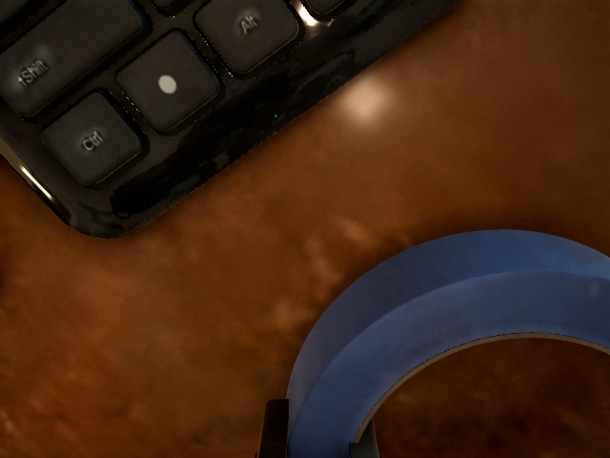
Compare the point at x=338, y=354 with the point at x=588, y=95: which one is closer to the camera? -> It looks like the point at x=338, y=354 is nearer.
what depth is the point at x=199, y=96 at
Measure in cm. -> Close to 15.9 centimeters.
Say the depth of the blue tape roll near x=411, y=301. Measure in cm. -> 14.1 centimeters or so.
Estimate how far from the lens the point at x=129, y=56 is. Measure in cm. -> Maybe 15.8 centimeters.
